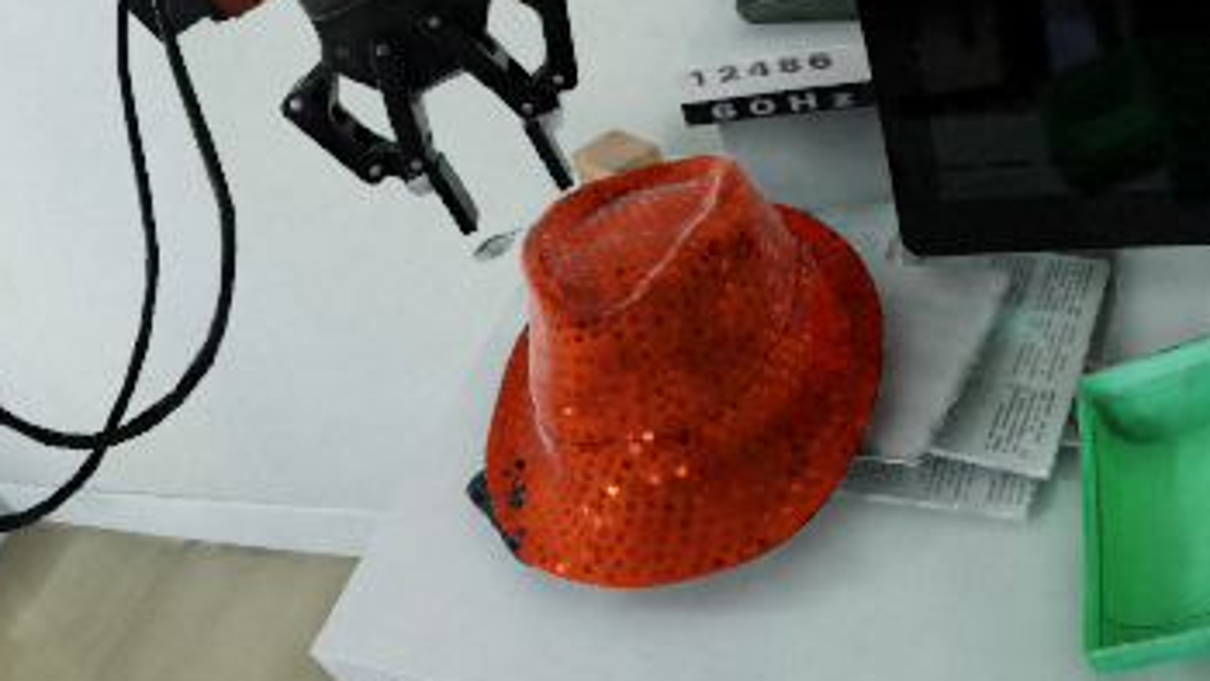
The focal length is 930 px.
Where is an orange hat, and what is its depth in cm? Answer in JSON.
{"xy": [655, 288], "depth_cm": 37.8}
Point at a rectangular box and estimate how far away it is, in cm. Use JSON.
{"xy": [717, 88], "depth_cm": 53.7}
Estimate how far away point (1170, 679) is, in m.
0.286
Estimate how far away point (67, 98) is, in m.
0.896
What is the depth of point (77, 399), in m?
1.376
